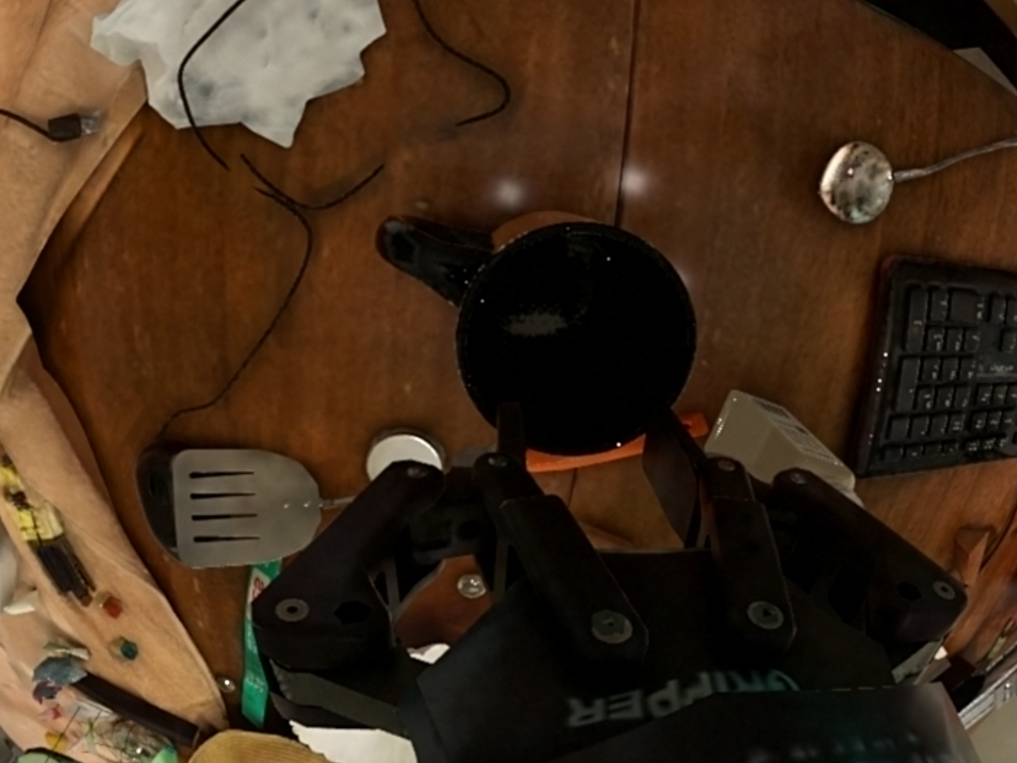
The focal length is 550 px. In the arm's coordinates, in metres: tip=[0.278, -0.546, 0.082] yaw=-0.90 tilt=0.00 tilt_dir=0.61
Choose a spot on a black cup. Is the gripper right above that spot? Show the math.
Black cup: pixel (567, 289)
Going straight down, the gripper lands at: (549, 338)
Gap right in the picture ≈ 0.008 m
Gap up in the picture ≈ 0.025 m
Picture right, in the arm's axes = (cos(yaw), sin(yaw)) = (cos(-0.90), sin(-0.90)) = (0.622, -0.783)
Picture up, in the arm's axes = (-sin(yaw), cos(yaw)) = (0.783, 0.622)
Move = gap right · picture right + gap up · picture up = 0.008 · (0.622, -0.783) + 0.025 · (0.783, 0.622) = (0.025, 0.009) m
Goal = tip + move = (0.278, -0.546) + (0.025, 0.009) = (0.303, -0.537) m
Distance to move = √(0.025² + 0.009²) = 0.027 m
Lined up (within 0.02 m)? 0.027 ≥ 0.02, so no
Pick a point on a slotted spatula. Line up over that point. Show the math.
Slotted spatula: pixel (283, 480)
Going straight down, the gripper lands at: (549, 338)
Gap right in the picture ≈ -0.146 m
Gap up in the picture ≈ -0.084 m
Picture right, in the arm's axes = (cos(yaw), sin(yaw)) = (cos(-0.90), sin(-0.90)) = (0.622, -0.783)
Picture up, in the arm's axes = (-sin(yaw), cos(yaw)) = (0.783, 0.622)
Move = gap right · picture right + gap up · picture up = -0.146 · (0.622, -0.783) + (-0.084) · (0.783, 0.622) = (-0.157, 0.062) m
Goal = tip + move = (0.278, -0.546) + (-0.157, 0.062) = (0.121, -0.484) m
Distance to move = √((-0.157)² + 0.062²) = 0.169 m
Lined up before the move (within 0.02 m)? 0.169 ≥ 0.02, so no
